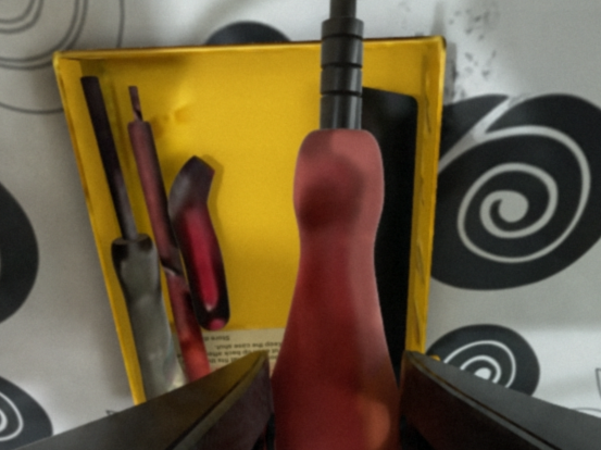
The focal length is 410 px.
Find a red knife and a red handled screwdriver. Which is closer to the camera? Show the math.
Red knife: pixel (192, 177), depth ≈ 12.4 cm
Red handled screwdriver: pixel (323, 345), depth ≈ 6.7 cm
Depths: 6.7 < 12.4
Closer to the camera: red handled screwdriver
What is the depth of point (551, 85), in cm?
12.8
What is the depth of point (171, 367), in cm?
14.6
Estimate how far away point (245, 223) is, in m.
0.138
